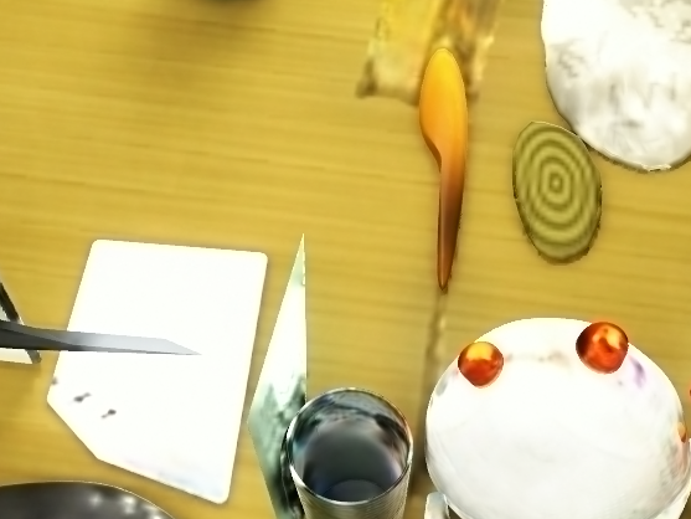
Quick sanity check: the white egg-shaped toy at pixel [565, 457] more than 0.7 m out from the camera? Write 1 for yes and 0 for no.
1
I want to know how far the orange utensil at pixel [442, 133] is from the camera. Answer in a sentence.
The camera's distance to the orange utensil at pixel [442, 133] comes out to 1.68 m.
What depth would a depth sensor at the camera report for the cylindrical tumbler at pixel [326, 460]? Answer in a sentence.
Seen from the camera, the cylindrical tumbler at pixel [326, 460] lies at a depth of 1.51 m.
